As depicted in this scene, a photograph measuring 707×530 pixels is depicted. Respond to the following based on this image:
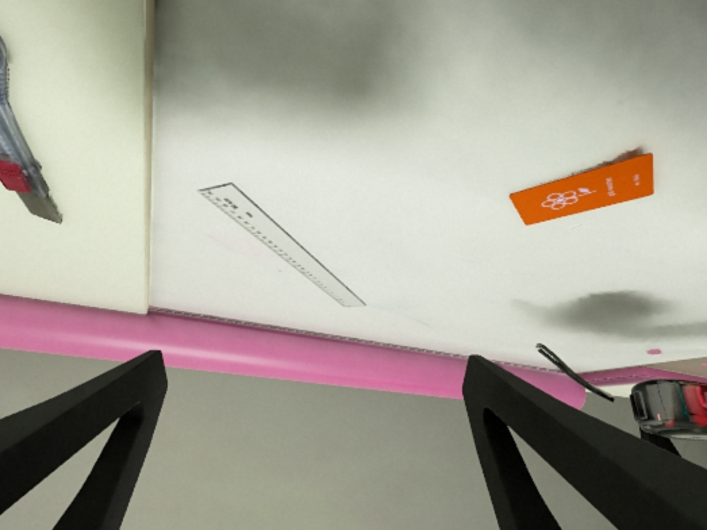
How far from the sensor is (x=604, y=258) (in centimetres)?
39.7

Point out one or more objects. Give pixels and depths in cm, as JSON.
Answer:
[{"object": "pink roll", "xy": [344, 358], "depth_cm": 69.6}, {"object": "orange card", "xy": [552, 206], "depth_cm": 30.9}, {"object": "clear ruler", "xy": [221, 198], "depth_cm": 30.6}]

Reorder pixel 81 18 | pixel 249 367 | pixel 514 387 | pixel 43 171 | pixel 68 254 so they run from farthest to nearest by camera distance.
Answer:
pixel 249 367, pixel 68 254, pixel 43 171, pixel 81 18, pixel 514 387

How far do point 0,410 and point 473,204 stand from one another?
927 millimetres

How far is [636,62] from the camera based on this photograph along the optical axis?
23.0 cm

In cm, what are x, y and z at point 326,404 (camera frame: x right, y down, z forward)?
(-7.5, 36.5, 100.7)

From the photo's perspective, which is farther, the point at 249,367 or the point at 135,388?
the point at 249,367

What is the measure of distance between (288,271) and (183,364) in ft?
0.943

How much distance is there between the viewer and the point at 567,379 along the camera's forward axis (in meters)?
0.940

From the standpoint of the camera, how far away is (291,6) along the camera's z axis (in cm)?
17.2

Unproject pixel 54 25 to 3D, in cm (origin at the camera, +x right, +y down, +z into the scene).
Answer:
(-13.2, -10.6, 15.7)

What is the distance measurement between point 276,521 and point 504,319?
0.687 metres

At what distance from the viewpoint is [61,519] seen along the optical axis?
8.1cm

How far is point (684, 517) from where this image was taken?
5.1cm

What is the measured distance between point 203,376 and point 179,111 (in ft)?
2.610

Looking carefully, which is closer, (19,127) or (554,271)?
(19,127)

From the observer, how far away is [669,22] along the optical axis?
0.757ft

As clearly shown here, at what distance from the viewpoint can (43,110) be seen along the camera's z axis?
0.659 feet
